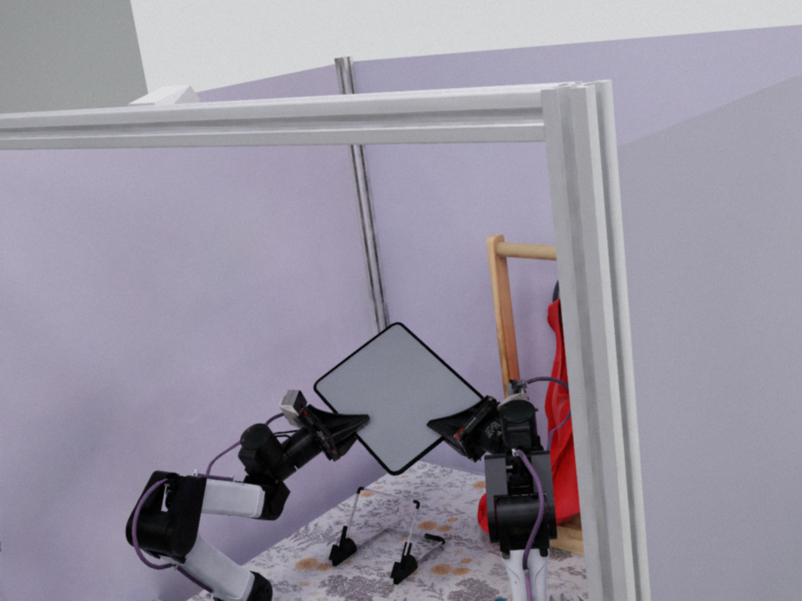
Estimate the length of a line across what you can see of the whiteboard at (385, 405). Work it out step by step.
Real size: about 21.4 cm
Endpoints: (353, 434), (439, 357)
Apparent size = sqrt((439 - 353)^2 + (434 - 357)^2) = 115 px
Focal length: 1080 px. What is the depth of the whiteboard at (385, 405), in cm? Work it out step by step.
Distance from the camera = focal length * real size / apparent size = 1080 * 21.4 / 115 = 201.0 cm
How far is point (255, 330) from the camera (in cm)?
224.6
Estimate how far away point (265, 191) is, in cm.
223.5
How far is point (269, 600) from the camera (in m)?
1.851
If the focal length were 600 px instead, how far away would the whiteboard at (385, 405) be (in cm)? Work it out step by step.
Distance from the camera = focal length * real size / apparent size = 600 * 21.4 / 115 = 111.7 cm
